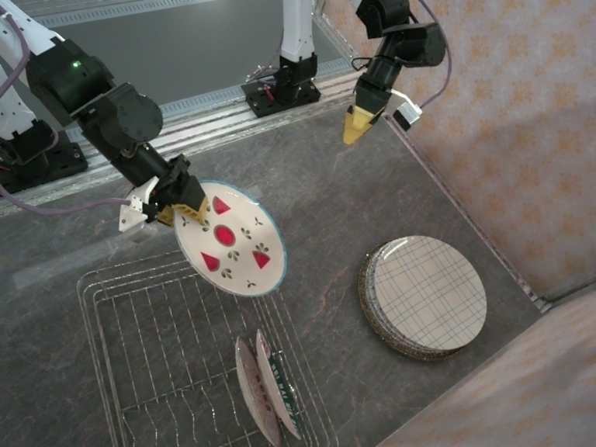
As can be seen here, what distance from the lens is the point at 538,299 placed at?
1074 millimetres

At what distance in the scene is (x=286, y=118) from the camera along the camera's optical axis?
118.6cm

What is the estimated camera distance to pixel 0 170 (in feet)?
2.939

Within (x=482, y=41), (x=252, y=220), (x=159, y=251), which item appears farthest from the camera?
(x=482, y=41)

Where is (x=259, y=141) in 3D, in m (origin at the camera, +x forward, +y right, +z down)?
(1.101, -0.093, -0.198)

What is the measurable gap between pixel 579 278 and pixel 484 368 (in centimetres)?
33.4

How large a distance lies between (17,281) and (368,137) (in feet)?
2.785

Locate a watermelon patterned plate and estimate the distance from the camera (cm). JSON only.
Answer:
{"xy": [258, 258], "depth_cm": 72.9}

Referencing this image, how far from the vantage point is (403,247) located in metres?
0.999

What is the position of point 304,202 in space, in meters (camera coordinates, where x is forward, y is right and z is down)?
(1.044, 0.015, -0.049)

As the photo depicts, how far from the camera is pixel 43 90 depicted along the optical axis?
1.780ft

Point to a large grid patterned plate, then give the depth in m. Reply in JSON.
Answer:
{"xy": [408, 285], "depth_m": 0.959}

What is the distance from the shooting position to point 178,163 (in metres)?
0.622

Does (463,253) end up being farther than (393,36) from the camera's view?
Yes

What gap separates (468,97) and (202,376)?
2.835 ft

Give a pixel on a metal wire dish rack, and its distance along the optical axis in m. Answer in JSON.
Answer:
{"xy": [98, 272], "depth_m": 0.743}

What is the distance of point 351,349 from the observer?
2.936 ft

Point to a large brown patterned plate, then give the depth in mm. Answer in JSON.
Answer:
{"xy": [362, 272], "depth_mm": 961}

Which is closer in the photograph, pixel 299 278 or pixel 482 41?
pixel 299 278

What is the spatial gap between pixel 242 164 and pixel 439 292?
523 millimetres

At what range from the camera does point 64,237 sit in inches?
34.36
